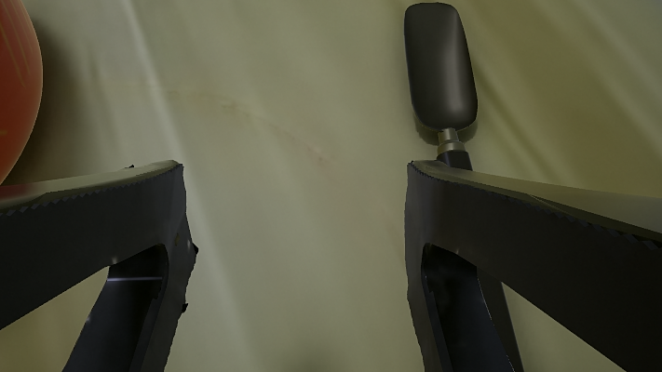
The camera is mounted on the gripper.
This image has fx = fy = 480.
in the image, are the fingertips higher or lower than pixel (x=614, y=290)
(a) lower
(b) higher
b
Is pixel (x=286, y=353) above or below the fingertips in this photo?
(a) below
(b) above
a
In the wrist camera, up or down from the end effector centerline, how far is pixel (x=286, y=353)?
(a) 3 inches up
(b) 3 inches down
b
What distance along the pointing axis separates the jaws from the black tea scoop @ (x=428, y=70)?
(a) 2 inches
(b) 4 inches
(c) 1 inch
b
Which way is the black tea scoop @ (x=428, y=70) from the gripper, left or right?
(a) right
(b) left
a
